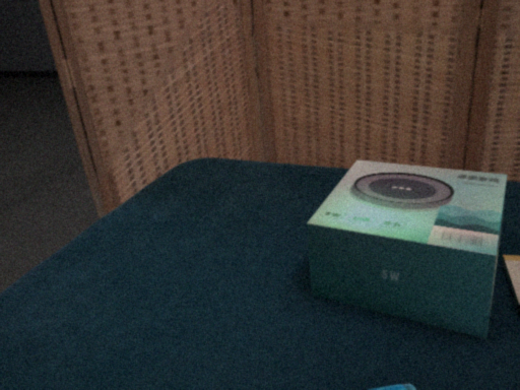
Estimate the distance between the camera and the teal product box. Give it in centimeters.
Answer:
46.4 cm
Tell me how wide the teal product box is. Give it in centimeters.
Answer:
16.3 cm
